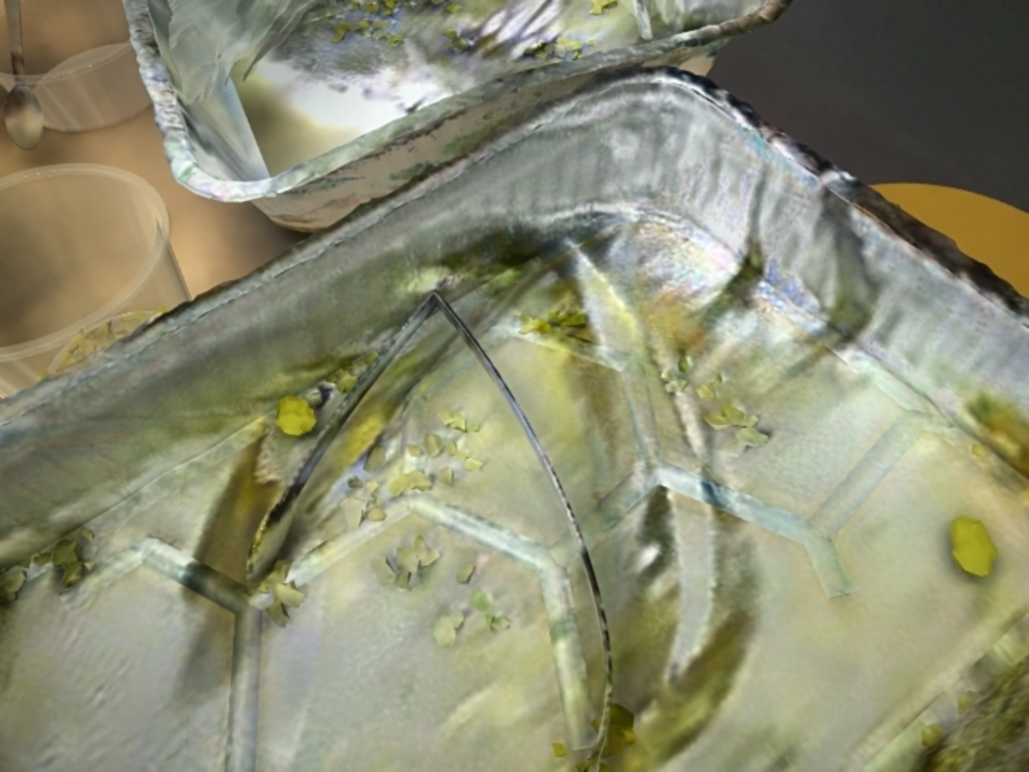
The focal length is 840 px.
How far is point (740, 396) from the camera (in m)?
0.355
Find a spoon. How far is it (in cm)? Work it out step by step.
Location: (23, 101)
Endpoints: (23, 84), (23, 149)
Apparent size = 149 - 84 = 65 px
Physical size ≈ 3.5 cm
Depth = focal length * physical size / apparent size = 840 * 3.5 / 65 = 45.2 cm
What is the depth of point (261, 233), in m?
0.439
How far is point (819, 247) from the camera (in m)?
0.360
